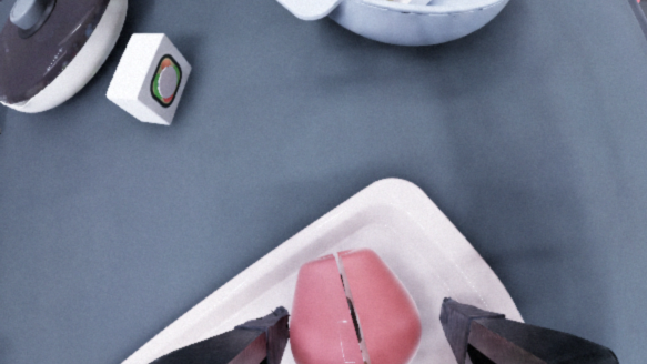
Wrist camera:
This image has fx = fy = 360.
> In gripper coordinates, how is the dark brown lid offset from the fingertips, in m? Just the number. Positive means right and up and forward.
(-0.195, 0.148, 0.042)
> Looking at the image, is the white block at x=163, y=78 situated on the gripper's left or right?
left
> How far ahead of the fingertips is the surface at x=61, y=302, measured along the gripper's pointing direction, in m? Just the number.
0.013
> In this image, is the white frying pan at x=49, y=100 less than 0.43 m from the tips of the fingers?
yes
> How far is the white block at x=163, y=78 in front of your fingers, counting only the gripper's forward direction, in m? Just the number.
0.045
